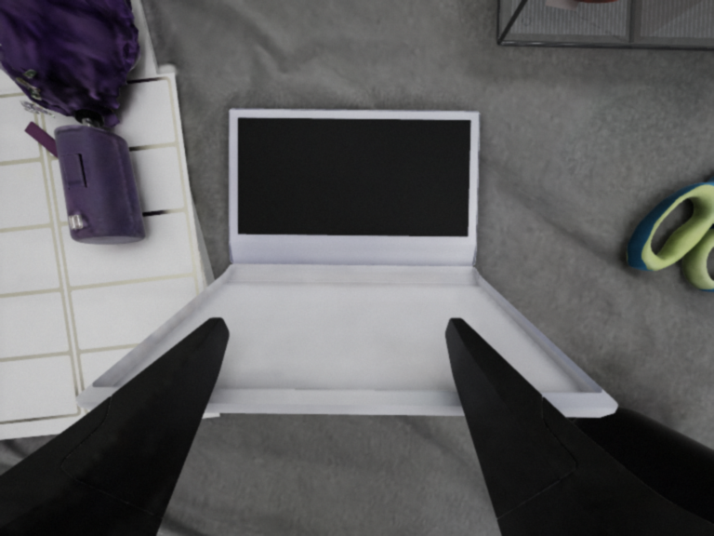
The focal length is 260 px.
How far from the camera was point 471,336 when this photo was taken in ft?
0.28

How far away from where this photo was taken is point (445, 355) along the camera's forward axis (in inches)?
4.81

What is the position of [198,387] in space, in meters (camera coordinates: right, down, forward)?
(-0.051, 0.038, 0.083)

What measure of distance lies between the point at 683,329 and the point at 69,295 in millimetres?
490

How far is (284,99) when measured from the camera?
203 mm

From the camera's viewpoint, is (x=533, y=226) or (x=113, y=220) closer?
(x=113, y=220)

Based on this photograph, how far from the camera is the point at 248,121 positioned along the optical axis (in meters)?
0.20

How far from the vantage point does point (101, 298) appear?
7.98 inches

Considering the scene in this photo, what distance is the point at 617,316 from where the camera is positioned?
0.680 feet

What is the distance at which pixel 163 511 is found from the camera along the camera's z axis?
2.85 inches

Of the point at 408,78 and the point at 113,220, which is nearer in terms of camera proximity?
the point at 113,220

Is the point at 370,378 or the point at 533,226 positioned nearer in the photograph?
the point at 370,378

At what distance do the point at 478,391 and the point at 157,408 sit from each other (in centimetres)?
8.9

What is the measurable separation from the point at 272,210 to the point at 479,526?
30.6 centimetres

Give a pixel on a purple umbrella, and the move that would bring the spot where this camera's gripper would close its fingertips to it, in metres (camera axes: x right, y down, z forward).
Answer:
[55, 60], offset (-0.182, -0.152, 0.063)

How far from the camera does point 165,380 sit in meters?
0.07

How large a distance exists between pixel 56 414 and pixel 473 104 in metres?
0.41

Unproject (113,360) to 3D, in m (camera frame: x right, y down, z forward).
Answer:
(-0.193, 0.073, 0.204)
